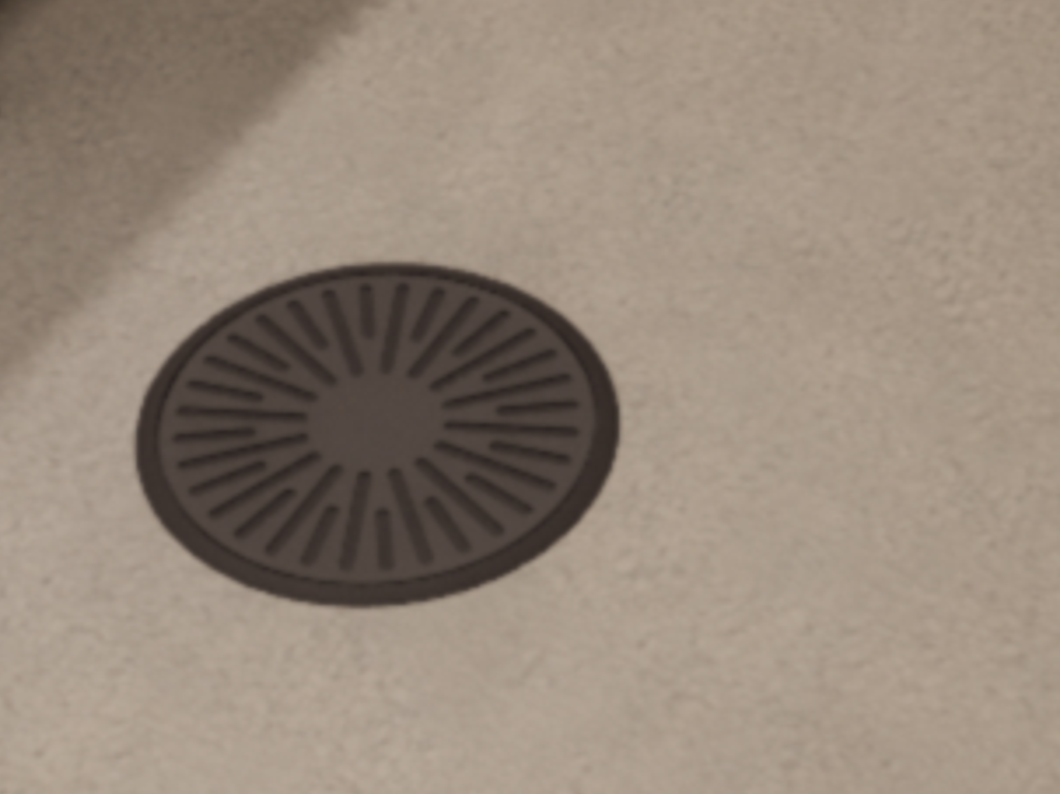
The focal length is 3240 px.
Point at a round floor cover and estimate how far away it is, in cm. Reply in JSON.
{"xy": [355, 452], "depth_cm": 153.3}
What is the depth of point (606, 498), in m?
1.505
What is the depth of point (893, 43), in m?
1.702
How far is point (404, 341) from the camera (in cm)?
158.0
